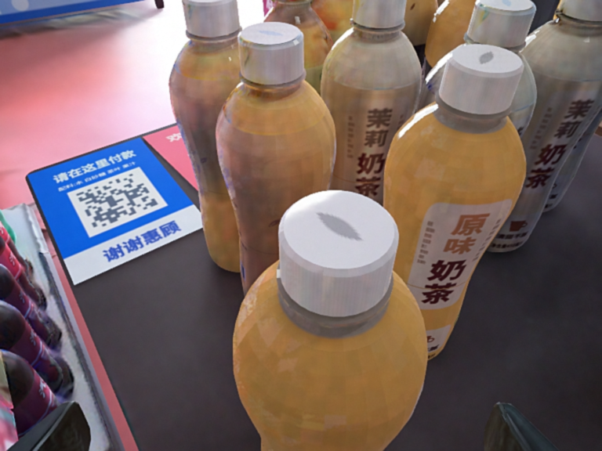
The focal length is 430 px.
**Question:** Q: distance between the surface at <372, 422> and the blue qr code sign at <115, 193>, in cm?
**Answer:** 40 centimeters.

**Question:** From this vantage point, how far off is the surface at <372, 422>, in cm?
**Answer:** 12 centimeters.

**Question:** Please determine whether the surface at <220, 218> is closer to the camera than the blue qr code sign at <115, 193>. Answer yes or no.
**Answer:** Yes.

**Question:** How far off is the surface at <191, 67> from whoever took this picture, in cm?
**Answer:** 25 centimeters.

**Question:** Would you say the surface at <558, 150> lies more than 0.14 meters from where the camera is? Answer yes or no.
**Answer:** Yes.

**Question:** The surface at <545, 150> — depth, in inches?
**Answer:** 12 inches.

